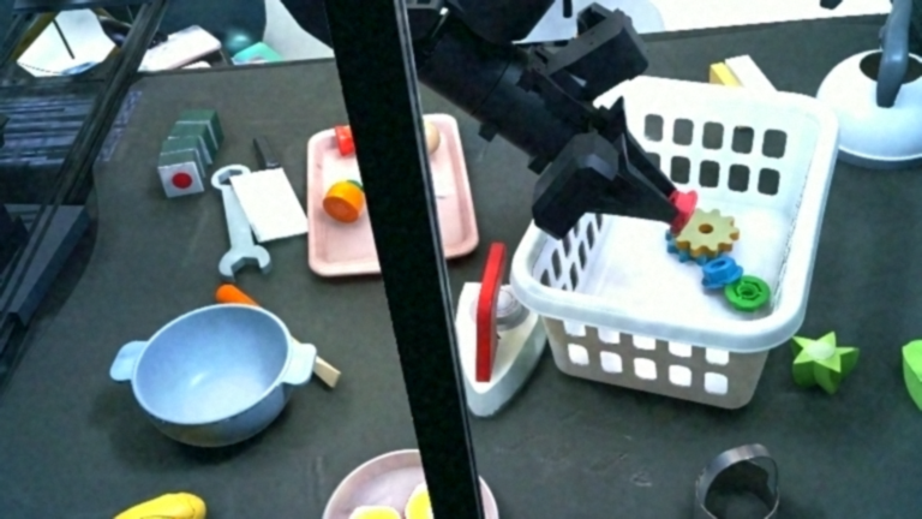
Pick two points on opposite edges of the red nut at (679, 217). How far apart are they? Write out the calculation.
Actual size ≈ 2.9 cm
Opposite edges: (676, 234), (684, 193)
Size in pixels = √((684 - 676)² + (234 - 193)²) = 42 px
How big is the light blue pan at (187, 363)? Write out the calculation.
Actual size ≈ 12.1 cm
Opposite edges: (155, 426), (268, 312)
Size in pixels = √((268 - 155)² + (426 - 312)²) = 161 px
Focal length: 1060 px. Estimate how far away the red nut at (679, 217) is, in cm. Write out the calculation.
Depth = focal length · actual size / size in pixels = 1060 · 2.9 / 42 = 73.2 cm
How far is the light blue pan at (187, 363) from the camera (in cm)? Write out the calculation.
Depth = focal length · actual size / size in pixels = 1060 · 12.1 / 161 = 79.7 cm
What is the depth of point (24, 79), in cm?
122.2
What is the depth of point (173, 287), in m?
0.94
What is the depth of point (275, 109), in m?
1.12
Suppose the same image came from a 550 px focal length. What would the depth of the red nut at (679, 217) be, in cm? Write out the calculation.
Depth = focal length · actual size / size in pixels = 550 · 2.9 / 42 = 38.0 cm
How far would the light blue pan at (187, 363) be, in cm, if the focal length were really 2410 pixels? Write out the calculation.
Depth = focal length · actual size / size in pixels = 2410 · 12.1 / 161 = 181.1 cm
